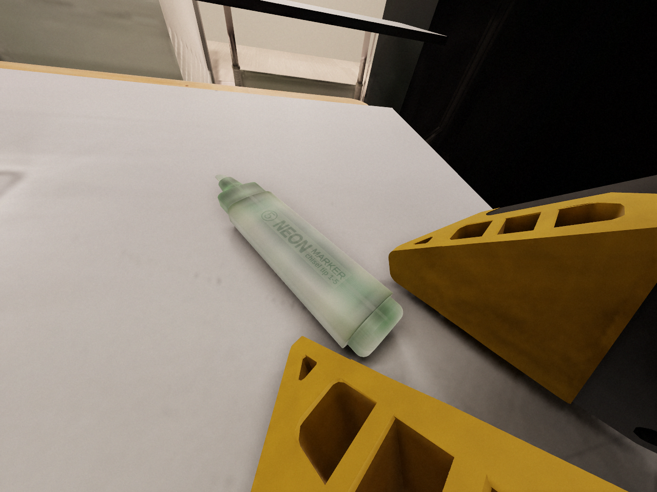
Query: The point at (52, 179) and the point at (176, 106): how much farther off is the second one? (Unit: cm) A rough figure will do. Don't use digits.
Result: Seven centimetres
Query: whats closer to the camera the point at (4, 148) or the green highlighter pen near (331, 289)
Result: The green highlighter pen near (331, 289)
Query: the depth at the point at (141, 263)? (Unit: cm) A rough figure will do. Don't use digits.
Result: Eight centimetres
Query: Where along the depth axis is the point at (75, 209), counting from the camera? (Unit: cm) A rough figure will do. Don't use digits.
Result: Ten centimetres
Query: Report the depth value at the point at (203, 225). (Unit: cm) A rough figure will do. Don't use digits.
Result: Ten centimetres
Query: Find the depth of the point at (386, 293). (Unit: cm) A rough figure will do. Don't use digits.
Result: Seven centimetres
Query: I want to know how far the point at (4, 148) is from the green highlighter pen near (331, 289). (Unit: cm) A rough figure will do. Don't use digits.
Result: Twenty centimetres
